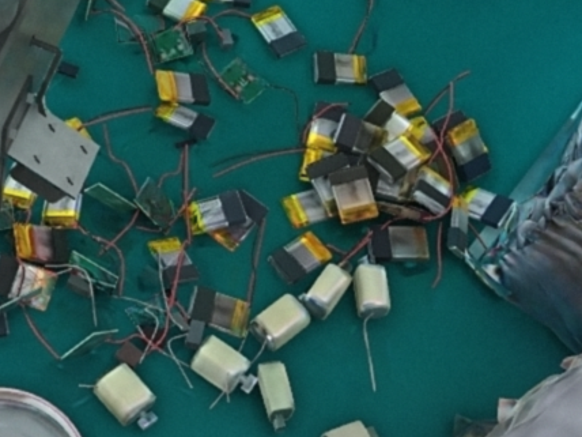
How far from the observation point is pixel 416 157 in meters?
0.822

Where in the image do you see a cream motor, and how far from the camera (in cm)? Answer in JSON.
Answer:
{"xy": [268, 381], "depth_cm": 73.7}

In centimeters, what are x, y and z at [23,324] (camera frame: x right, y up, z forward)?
(-13.5, -5.3, 74.5)

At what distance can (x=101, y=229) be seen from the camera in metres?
0.781

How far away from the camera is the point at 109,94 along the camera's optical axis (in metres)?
0.822

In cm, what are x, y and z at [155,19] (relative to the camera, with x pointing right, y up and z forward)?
(-7.7, 11.2, 85.0)

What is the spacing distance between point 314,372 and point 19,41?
0.290 meters

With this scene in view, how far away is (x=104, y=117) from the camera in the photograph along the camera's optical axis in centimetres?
81.4

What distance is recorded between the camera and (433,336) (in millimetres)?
793

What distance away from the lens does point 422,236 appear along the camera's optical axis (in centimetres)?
81.4

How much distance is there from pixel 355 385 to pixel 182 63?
0.210 meters

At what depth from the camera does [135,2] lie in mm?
855

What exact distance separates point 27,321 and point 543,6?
377 mm

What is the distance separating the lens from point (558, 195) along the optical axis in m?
0.797
